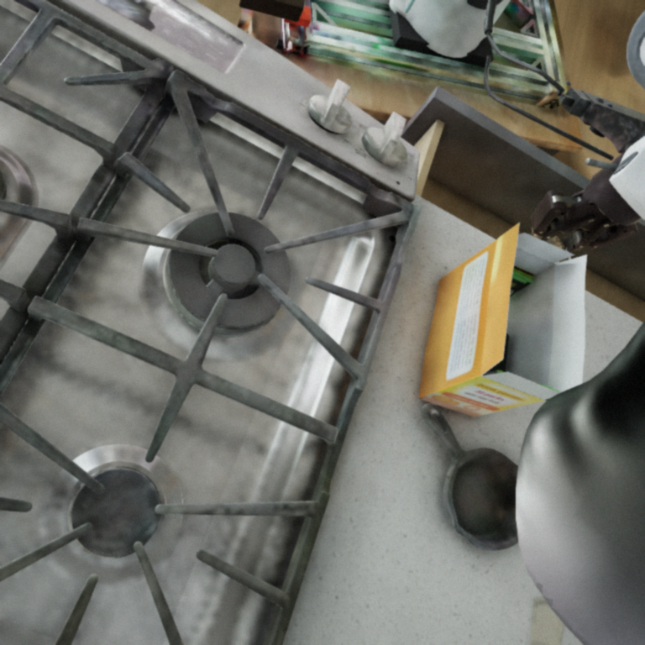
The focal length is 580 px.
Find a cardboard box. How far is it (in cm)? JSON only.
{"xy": [474, 348], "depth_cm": 50.9}
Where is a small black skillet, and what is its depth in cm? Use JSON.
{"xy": [481, 479], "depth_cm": 57.6}
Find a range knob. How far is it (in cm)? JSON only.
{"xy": [338, 119], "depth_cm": 60.5}
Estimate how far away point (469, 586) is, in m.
0.54
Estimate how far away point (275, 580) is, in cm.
47.5
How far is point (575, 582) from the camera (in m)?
0.21
